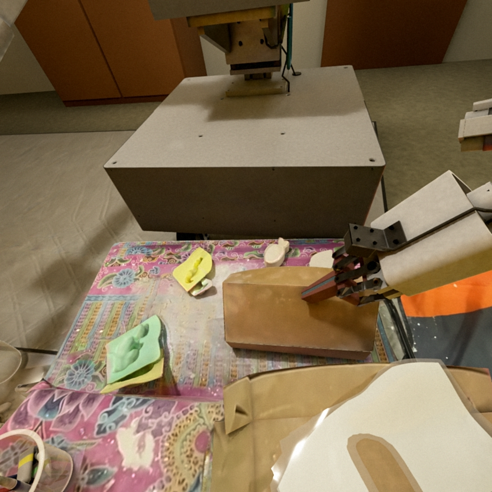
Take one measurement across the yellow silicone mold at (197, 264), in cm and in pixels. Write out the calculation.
Actual size: about 9.0 cm
Edge pixels: (178, 282), (209, 254)
Apparent size = sqrt((209 - 178)^2 + (282 - 254)^2) = 42 px
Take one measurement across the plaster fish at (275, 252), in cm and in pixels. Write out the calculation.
Actual size: about 4.3 cm
Edge pixels: (266, 248), (284, 257)
Apparent size = sqrt((284 - 266)^2 + (257 - 248)^2) = 20 px
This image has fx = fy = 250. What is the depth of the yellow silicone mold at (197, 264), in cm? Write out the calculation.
Depth = focal length * actual size / apparent size = 250 * 9.0 / 42 = 53.6 cm
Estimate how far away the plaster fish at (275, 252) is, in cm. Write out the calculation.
Depth = focal length * actual size / apparent size = 250 * 4.3 / 20 = 53.8 cm
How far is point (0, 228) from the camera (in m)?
1.043
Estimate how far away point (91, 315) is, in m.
0.504
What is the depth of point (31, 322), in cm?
73.2
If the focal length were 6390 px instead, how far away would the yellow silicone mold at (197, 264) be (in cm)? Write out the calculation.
Depth = focal length * actual size / apparent size = 6390 * 9.0 / 42 = 1369.3 cm
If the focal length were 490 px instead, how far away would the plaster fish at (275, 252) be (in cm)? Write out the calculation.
Depth = focal length * actual size / apparent size = 490 * 4.3 / 20 = 105.3 cm
